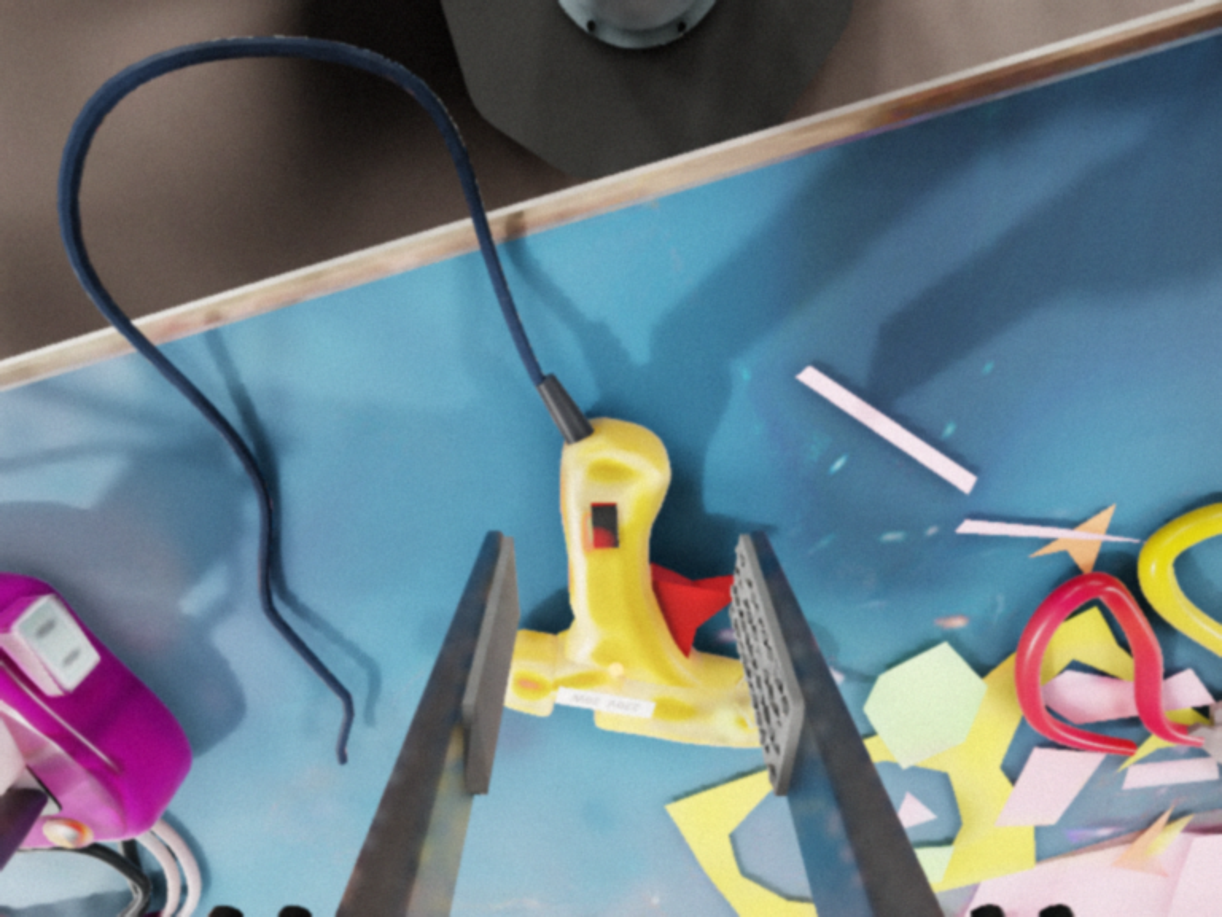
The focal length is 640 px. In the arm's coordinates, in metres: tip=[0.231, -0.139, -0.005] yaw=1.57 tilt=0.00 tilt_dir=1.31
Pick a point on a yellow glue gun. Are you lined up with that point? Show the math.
Yellow glue gun: at (608, 500)
Going straight down, the gripper lands at: (623, 524)
Gap right in the image ≈ -0.004 m
Gap up in the image ≈ 0.008 m
Image right, in the arm's axes = (cos(yaw), sin(yaw)) = (cos(1.57), sin(1.57)) = (0.001, 1.000)
Image up, in the arm's axes = (-sin(yaw), cos(yaw)) = (-1.000, 0.001)
Move = gap right × image right + gap up × image up = -0.004 × (0.001, 1.000) + 0.008 × (-1.000, 0.001) = (-0.008, -0.004) m
New position = tip + move = (0.231, -0.139) + (-0.008, -0.004) = (0.223, -0.143) m
Distance to move = √((-0.008)² + (-0.004)²) = 0.009 m
Lined up (within 0.02 m)? 0.009 < 0.02, so yes
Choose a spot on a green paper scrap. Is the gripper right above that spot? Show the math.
Green paper scrap: at (939, 682)
Going straight down, the gripper lands at: (623, 524)
Gap right in the image ≈ 0.115 m
Gap up in the image ≈ -0.082 m
Image right, in the arm's axes = (cos(yaw), sin(yaw)) = (cos(1.57), sin(1.57)) = (0.001, 1.000)
Image up, in the arm's axes = (-sin(yaw), cos(yaw)) = (-1.000, 0.001)
Move = gap right × image right + gap up × image up = 0.115 × (0.001, 1.000) + (-0.082) × (-1.000, 0.001) = (0.082, 0.115) m
New position = tip + move = (0.231, -0.139) + (0.082, 0.115) = (0.313, -0.024) m
Distance to move = √(0.082² + 0.115²) = 0.141 m
Lined up (within 0.02 m)? 0.141 ≥ 0.02, so no
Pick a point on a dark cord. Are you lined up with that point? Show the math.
Dark cord: at (101, 105)
Going straight down, the gripper lands at: (623, 524)
Gap right in the image ≈ -0.109 m
Gap up in the image ≈ 0.101 m
Image right, in the arm's axes = (cos(yaw), sin(yaw)) = (cos(1.57), sin(1.57)) = (0.001, 1.000)
Image up, in the arm's axes = (-sin(yaw), cos(yaw)) = (-1.000, 0.001)
Move = gap right × image right + gap up × image up = -0.109 × (0.001, 1.000) + 0.101 × (-1.000, 0.001) = (-0.101, -0.109) m
New position = tip + move = (0.231, -0.139) + (-0.101, -0.109) = (0.130, -0.248) m
Distance to move = √((-0.101)² + (-0.109)²) = 0.149 m
Lined up (within 0.02 m)? 0.149 ≥ 0.02, so no
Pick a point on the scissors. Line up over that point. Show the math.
Scissors: at (1035, 645)
Going straight down, the gripper lands at: (623, 524)
Gap right in the image ≈ 0.138 m
Gap up in the image ≈ -0.058 m
Image right, in the arm's axes = (cos(yaw), sin(yaw)) = (cos(1.57), sin(1.57)) = (0.001, 1.000)
Image up, in the arm's axes = (-sin(yaw), cos(yaw)) = (-1.000, 0.001)
Move = gap right × image right + gap up × image up = 0.138 × (0.001, 1.000) + (-0.058) × (-1.000, 0.001) = (0.058, 0.138) m
New position = tip + move = (0.231, -0.139) + (0.058, 0.138) = (0.289, -0.001) m
Distance to move = √(0.058² + 0.138²) = 0.150 m
Already lined up (within 0.02 m)? 0.150 ≥ 0.02, so no
